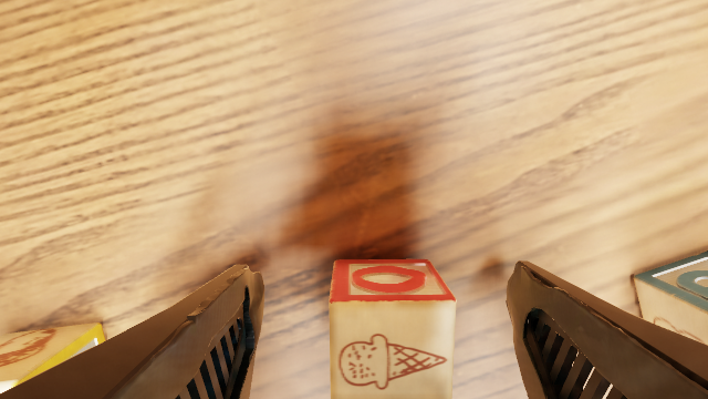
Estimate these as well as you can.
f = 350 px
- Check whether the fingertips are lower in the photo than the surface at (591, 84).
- Yes.
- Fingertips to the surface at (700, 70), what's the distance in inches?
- It's 4.3 inches.
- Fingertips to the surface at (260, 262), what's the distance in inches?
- It's 1.5 inches.
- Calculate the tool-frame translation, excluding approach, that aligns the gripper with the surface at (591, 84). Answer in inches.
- Move the gripper 2.4 inches right and 1.9 inches up.
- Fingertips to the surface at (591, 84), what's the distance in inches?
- It's 3.2 inches.
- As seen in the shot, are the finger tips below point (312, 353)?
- No.
